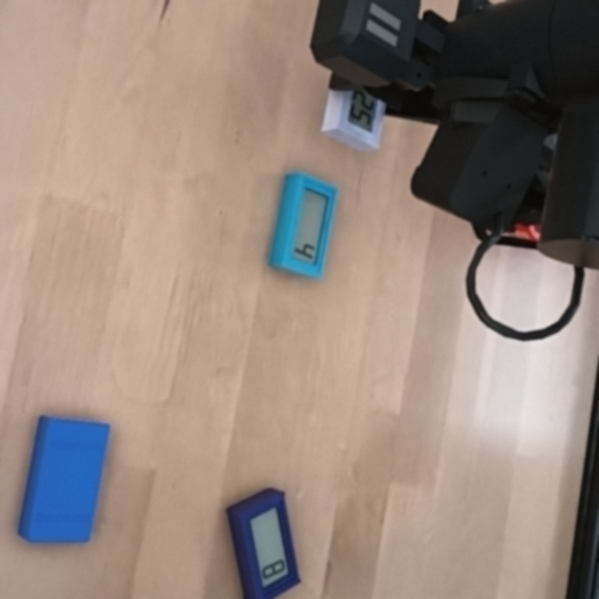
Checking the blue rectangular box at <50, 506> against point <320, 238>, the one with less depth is the blue rectangular box at <50, 506>.
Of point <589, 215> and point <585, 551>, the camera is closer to point <589, 215>.
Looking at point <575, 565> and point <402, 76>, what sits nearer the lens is point <402, 76>.
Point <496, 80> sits 381 millimeters from the camera.
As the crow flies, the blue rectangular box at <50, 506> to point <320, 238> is 224 millimeters.
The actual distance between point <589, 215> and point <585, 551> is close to 483 millimeters.
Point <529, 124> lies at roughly 398 millimeters from the camera.
